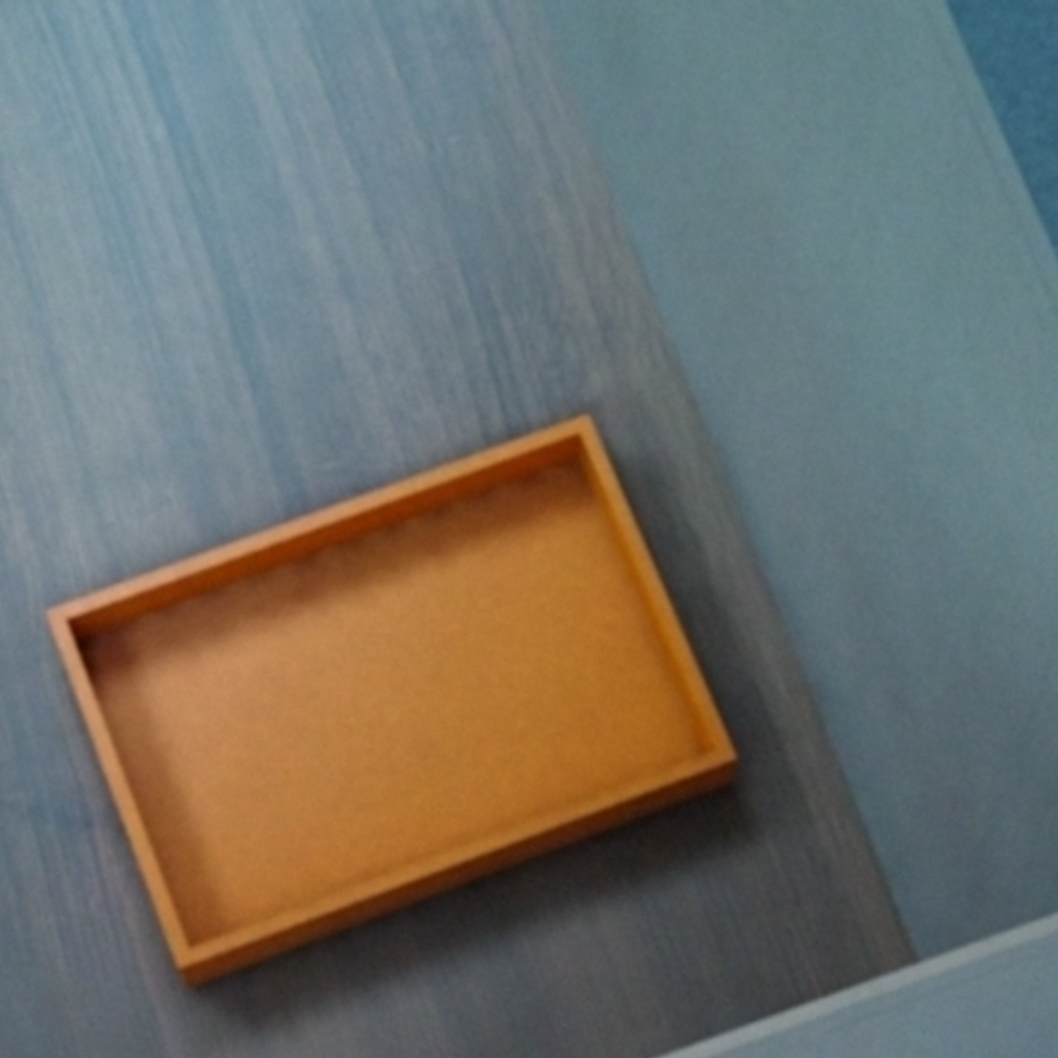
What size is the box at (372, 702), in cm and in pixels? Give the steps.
Real size ≈ 31.0 cm
Endpoints: (115, 800), (665, 593)
Size in the image = sqrt((665 - 115)^2 + (800 - 593)^2) = 588 px
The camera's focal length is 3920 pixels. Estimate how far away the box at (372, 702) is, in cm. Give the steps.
Distance from the camera = focal length * real size / size in the image = 3920 * 31.0 / 588 = 206.7 cm
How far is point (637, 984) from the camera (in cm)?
203.3
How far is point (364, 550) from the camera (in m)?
2.110
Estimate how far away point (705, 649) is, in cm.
209.8
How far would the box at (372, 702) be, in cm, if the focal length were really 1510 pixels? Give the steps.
Distance from the camera = focal length * real size / size in the image = 1510 * 31.0 / 588 = 79.6 cm
